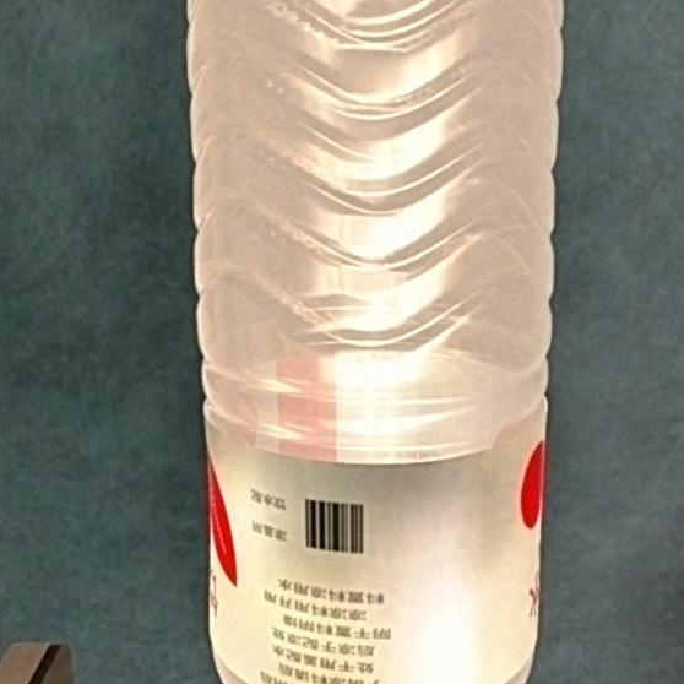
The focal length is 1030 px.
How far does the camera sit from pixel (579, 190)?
230 millimeters.

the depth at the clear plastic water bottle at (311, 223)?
167 millimeters.

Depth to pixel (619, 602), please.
257 millimeters.

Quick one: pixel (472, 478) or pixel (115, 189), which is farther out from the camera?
Pixel (115, 189).

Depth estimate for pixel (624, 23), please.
220 millimeters.

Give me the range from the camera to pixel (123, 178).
232 millimeters.

